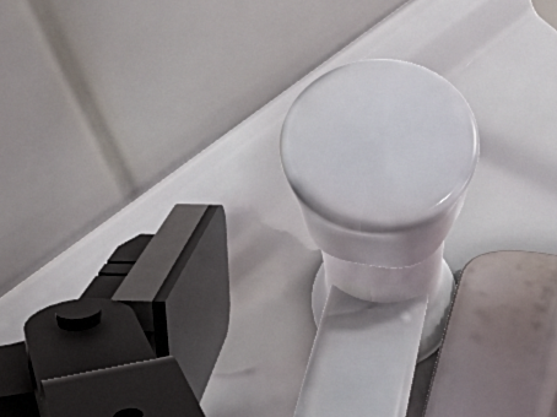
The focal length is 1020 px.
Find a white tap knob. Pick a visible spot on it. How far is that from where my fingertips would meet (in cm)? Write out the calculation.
Where the fingertips would meet: at (420, 271), depth ~ 15.5 cm
White tap knob: at (385, 118), depth ~ 20.2 cm
Forward = object depth - fingertip depth = 20.2 - 15.5 = 4.7 cm
Right of the fingertips ~ -0.4 cm
Down from the fingertips ~ -2.8 cm
Total distance = sqrt(forward**2 + right**2 + down**2) = sqrt(4.7**2 + (-0.4)**2 + (-2.8)**2) = 5.5 cm
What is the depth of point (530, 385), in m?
0.245
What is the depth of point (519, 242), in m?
0.283
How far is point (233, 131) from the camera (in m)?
0.271
